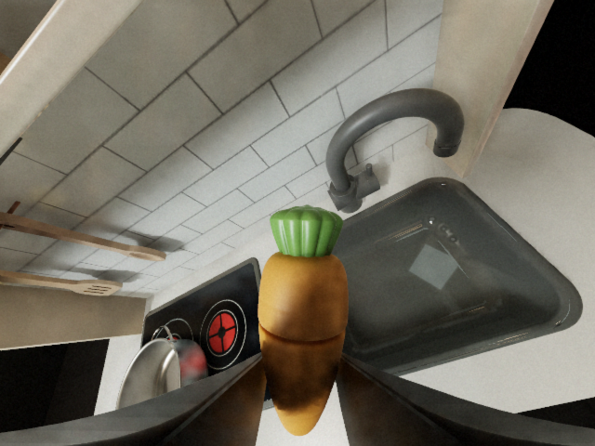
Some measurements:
Estimate the distance from the fingertips to the wooden slotted spatula at (87, 287).
Roughly 367 millimeters
Find the offset of the wooden spoon at (19, 224) from the fingertip point, expressed in the gripper frame.
249 millimeters left, 35 millimeters up, 100 millimeters forward
I want to know the distance between the gripper fingertips and the tap spout at (391, 108).
Roughly 179 millimeters
